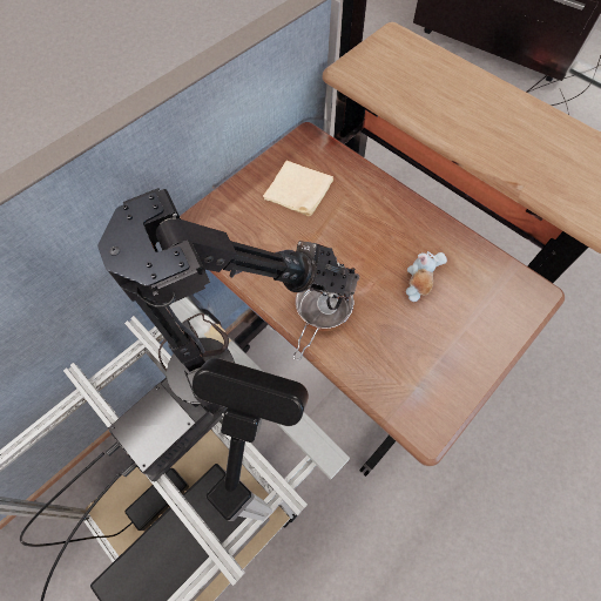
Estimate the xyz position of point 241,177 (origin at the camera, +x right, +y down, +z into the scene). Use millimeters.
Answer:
(-120, -248, 938)

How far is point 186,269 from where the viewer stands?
37.8 cm

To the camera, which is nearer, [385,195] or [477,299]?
[477,299]

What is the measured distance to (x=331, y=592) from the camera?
1156 millimetres

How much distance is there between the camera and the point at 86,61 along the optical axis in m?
2.05

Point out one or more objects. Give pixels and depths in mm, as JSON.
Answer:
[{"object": "yellow cloth", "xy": [289, 186], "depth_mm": 920}]

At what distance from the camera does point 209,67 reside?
74.7 centimetres

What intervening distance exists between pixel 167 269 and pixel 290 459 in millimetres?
1035

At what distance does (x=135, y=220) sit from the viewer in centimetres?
40.3

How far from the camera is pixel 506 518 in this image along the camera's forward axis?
1.23m

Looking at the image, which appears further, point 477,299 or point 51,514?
point 51,514

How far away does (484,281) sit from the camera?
826mm

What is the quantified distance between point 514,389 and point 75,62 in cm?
219.9

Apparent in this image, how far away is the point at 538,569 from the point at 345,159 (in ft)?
3.67

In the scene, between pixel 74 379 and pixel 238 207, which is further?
pixel 238 207

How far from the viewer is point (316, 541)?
1206 millimetres

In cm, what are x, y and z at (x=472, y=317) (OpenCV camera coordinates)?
(29.5, 2.9, 79.5)

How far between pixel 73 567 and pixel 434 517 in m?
0.94
